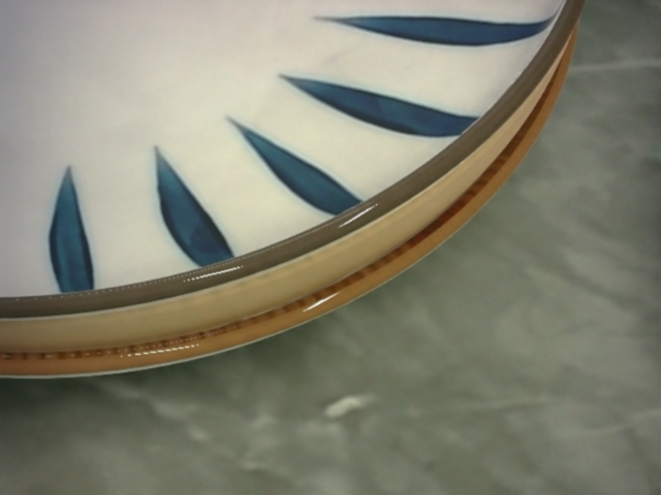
Operator: what depth is pixel x=218, y=41 at
I need it in centimeters. Tell me briefly.
Robot: Judging by eye, pixel x=218, y=41 is 61.7 cm from the camera.
Operator: Give the depth of pixel x=602, y=262 relative to the camera. I need it in centimeters. Answer in a sentence.
Robot: In this image, the depth of pixel x=602, y=262 is roughly 62.9 cm.
Operator: How far from pixel x=529, y=257 is pixel x=181, y=162 in centimeters? Tell me briefly.
Robot: The straight-line distance between pixel x=181, y=162 and pixel x=529, y=257 is 8.0 cm.
Operator: In the actual world, pixel x=452, y=0 is how far from pixel x=602, y=262 in centimeters? Tell me briefly.
Robot: Between pixel x=452, y=0 and pixel x=602, y=262, the distance is 6.1 cm.
